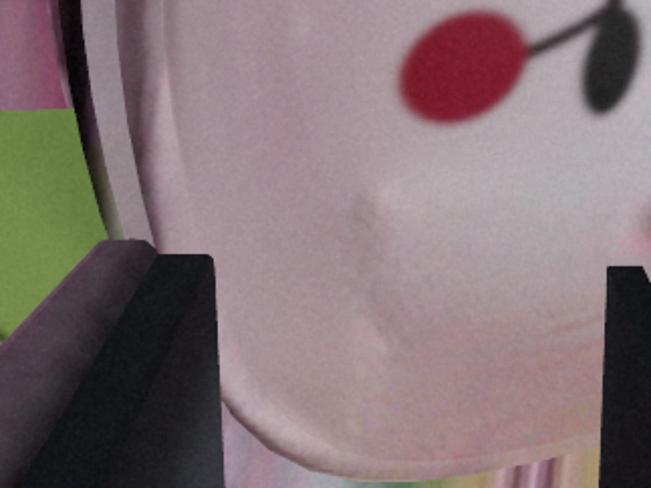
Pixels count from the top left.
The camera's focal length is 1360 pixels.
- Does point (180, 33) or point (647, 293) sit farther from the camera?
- point (180, 33)
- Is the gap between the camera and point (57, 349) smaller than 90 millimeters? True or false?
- true
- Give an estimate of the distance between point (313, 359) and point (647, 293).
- 99 millimeters
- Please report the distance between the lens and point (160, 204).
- 139 millimeters
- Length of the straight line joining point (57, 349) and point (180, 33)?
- 93 millimeters
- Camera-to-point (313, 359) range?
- 167 millimeters
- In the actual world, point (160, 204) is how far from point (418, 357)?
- 53 millimeters
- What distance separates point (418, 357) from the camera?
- 178 millimeters
